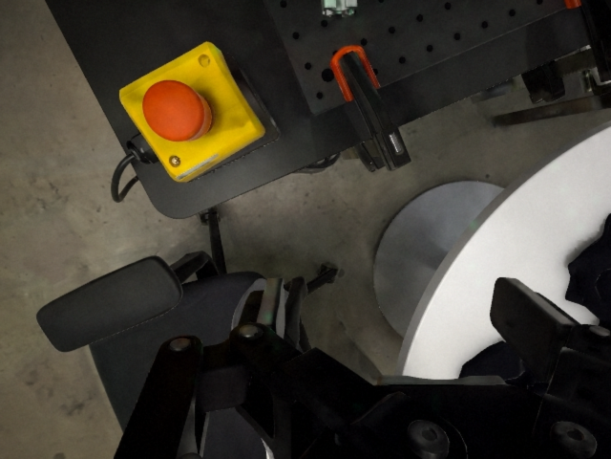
[request] How far from the emergency stop button at (184,112) is the spot at pixel (39,453)?
[reply] about 154.9 cm
[request] How far off is the emergency stop button at (184,112) from whoever took this picture?
[reply] about 23.0 cm
[request] What's the as-the-crow-flies distance from the spot at pixel (101,170) to the spot at pixel (282,442)?
[reply] about 119.6 cm
